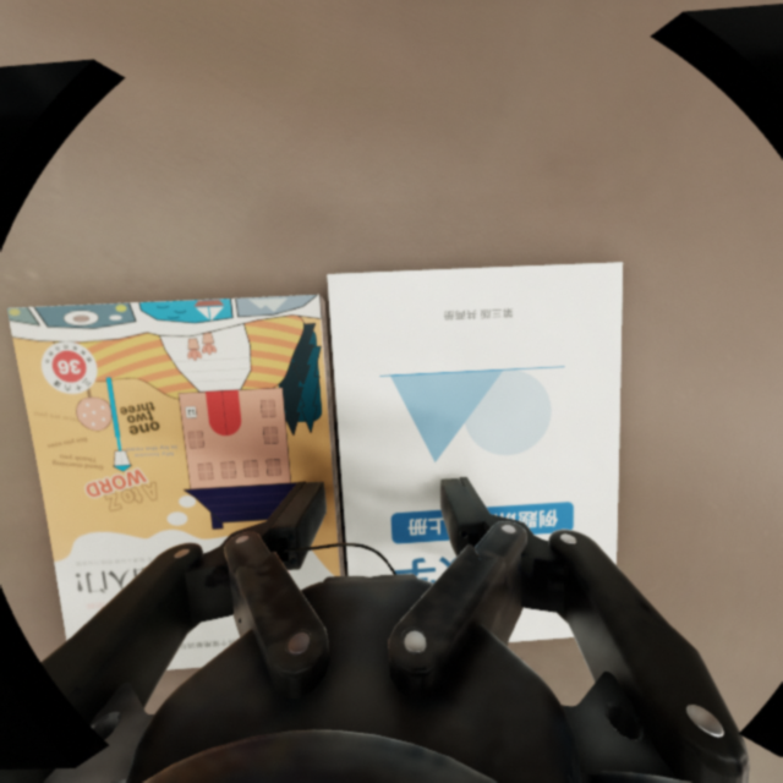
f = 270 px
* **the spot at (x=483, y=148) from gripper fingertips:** 22 centimetres.
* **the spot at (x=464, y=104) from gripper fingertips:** 24 centimetres.
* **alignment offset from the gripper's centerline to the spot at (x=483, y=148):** Right 6 centimetres and up 21 centimetres.
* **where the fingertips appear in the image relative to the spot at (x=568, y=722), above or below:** Above.
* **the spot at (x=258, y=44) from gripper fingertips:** 27 centimetres.
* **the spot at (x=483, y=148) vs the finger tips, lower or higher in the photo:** Higher.
